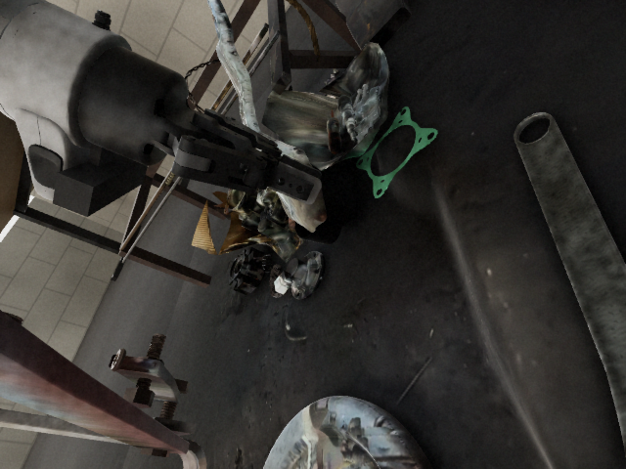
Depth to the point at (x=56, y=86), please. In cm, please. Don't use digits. Twenty-two centimetres.
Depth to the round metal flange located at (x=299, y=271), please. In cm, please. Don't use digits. Forty-six centimetres.
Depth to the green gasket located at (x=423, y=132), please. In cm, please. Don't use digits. Thirty-two centimetres.
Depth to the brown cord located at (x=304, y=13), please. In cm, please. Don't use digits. Thirty-nine centimetres.
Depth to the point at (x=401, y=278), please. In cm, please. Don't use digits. Thirty-four centimetres.
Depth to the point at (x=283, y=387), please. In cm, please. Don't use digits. Forty-two centimetres.
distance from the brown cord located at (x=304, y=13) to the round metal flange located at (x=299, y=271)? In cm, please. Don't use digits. Thirty centimetres.
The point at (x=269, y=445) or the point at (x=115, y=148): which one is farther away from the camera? The point at (x=269, y=445).
